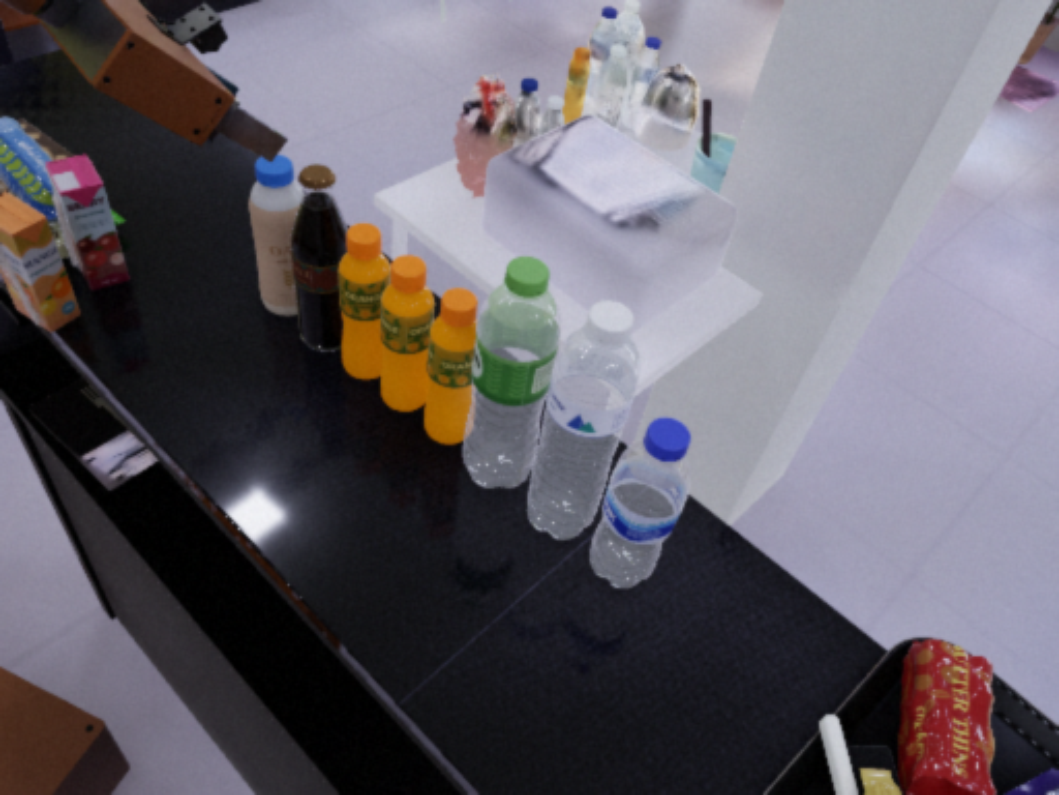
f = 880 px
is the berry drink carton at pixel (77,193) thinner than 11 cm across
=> yes
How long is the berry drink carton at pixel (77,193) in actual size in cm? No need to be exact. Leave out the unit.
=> 13
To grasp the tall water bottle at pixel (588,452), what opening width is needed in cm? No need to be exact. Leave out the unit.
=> 6
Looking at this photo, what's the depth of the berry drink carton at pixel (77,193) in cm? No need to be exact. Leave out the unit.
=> 79
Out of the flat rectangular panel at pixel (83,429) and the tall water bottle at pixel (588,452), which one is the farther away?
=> flat rectangular panel
